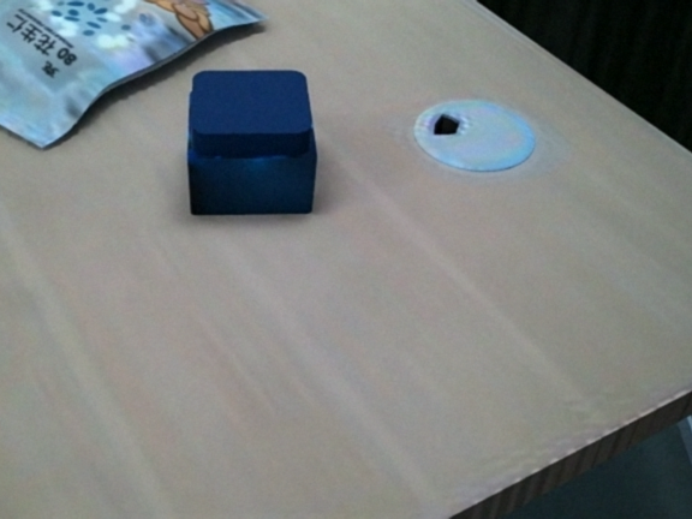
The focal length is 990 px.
Operator: I'd like the distance from the camera to the dark blue cuboid near 239,162. Roughly is fine.
Robot: ~49 centimeters
Operator: How wide does the hand have to open to take the dark blue cuboid near 239,162? Roughly is fine.
Robot: ~6 centimeters
